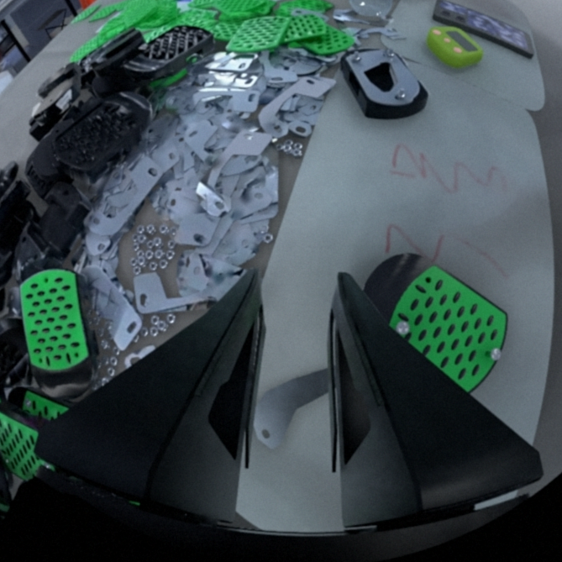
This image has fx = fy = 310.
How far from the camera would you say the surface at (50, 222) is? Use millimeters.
243 mm
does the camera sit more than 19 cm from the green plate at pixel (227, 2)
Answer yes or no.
yes
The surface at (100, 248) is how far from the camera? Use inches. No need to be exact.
10 in
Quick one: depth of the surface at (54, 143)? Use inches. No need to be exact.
8 in
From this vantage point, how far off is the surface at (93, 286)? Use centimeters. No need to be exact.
23 cm
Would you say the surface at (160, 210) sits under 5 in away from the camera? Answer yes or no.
no
